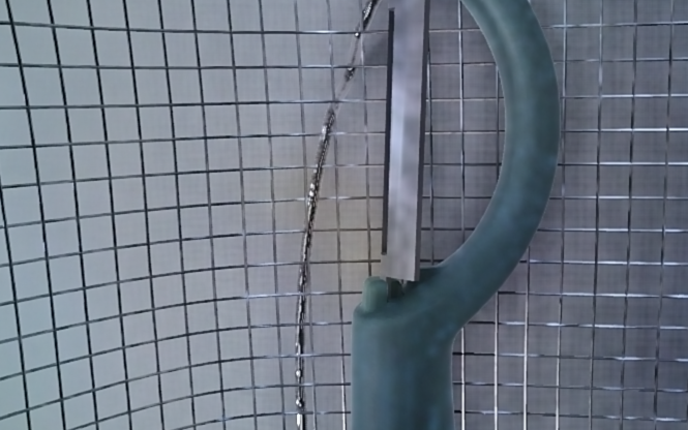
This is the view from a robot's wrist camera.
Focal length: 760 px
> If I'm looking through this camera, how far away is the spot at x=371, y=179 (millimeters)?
162 mm or so.
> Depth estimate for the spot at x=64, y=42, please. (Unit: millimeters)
The camera is 174 mm from the spot at x=64, y=42.
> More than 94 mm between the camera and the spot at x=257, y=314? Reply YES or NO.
YES
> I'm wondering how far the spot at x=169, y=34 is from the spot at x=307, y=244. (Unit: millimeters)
That's roughly 55 mm.
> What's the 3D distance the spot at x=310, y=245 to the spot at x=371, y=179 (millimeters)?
The distance is about 20 mm.
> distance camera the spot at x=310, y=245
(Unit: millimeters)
Roughly 154 mm from the viewpoint.
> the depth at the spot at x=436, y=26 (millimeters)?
About 154 mm from the camera.
